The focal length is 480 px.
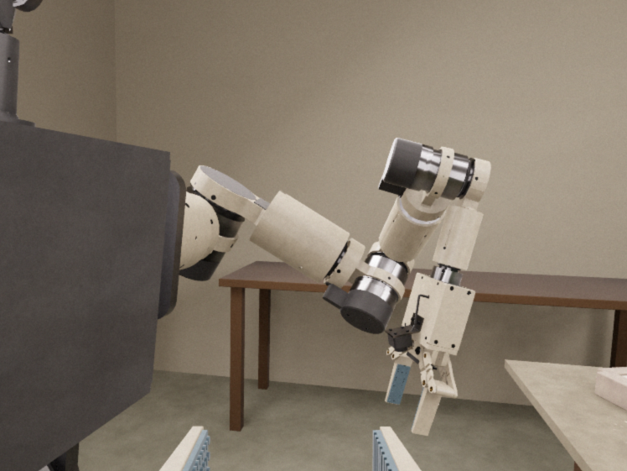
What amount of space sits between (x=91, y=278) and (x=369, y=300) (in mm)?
444

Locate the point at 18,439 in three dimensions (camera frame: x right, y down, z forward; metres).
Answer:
(-0.217, 0.150, 0.341)

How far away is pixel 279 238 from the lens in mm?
743

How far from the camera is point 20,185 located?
1.031 feet

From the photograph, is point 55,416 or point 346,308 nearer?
point 55,416

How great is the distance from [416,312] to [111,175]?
0.383 m

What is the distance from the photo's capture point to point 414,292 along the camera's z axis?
634 mm

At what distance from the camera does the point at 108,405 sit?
0.447 metres

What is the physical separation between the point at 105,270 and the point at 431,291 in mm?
376

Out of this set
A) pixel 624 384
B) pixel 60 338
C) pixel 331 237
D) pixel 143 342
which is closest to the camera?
pixel 60 338

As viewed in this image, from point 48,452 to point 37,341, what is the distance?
0.327 feet

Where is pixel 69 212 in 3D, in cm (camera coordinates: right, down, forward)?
(-18.8, -1.7, 36.3)

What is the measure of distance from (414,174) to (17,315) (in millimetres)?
437

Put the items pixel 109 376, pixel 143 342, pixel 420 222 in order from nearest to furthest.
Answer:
pixel 109 376 < pixel 143 342 < pixel 420 222

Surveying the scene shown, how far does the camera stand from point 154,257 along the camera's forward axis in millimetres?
493

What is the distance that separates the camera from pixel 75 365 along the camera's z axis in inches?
15.47

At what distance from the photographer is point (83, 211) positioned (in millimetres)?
377

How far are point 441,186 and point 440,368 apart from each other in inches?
8.68

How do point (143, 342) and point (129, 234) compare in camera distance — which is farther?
point (143, 342)

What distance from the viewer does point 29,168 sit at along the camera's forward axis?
32.0 centimetres

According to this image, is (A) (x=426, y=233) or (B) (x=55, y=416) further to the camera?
(A) (x=426, y=233)

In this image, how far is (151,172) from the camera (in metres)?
0.465

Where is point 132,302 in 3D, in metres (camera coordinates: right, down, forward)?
(-0.178, 0.066, 0.463)
